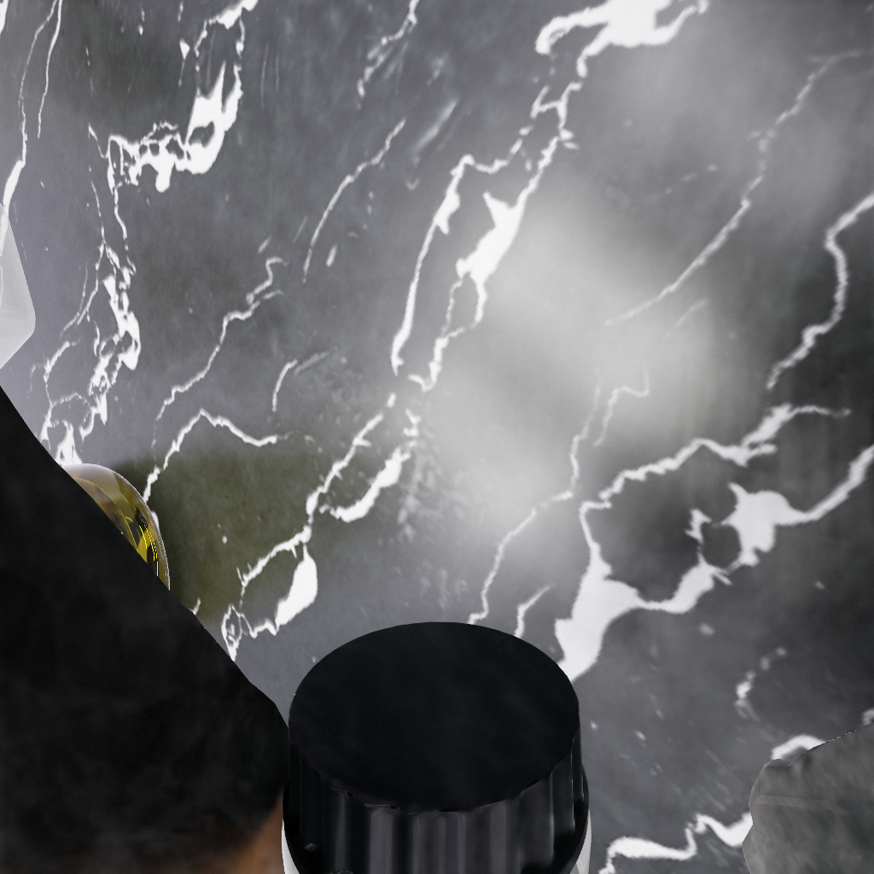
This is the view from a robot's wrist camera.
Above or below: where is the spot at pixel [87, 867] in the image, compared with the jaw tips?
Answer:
below
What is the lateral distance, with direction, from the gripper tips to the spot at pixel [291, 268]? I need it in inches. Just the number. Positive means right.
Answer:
-1.9
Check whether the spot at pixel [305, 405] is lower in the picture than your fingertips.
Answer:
no
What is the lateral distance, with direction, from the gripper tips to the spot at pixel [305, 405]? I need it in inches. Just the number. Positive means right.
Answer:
-1.7
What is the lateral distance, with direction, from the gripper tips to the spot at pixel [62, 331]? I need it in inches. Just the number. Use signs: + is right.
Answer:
-6.0
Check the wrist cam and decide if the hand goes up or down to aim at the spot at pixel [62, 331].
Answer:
up
